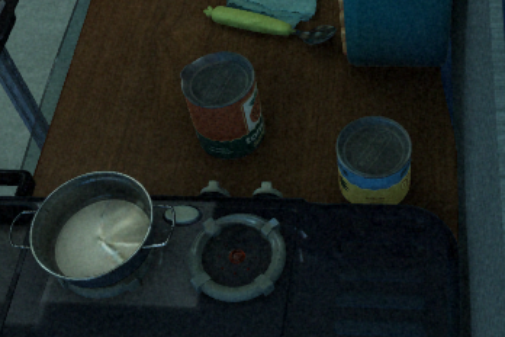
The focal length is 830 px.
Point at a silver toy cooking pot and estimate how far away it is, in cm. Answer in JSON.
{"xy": [99, 221], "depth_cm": 69.5}
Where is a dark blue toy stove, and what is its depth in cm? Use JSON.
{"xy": [302, 321], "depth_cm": 64.8}
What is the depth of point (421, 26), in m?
0.775
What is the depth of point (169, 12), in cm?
91.9
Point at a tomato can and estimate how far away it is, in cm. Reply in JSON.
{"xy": [222, 137], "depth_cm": 76.6}
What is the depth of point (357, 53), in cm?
81.0
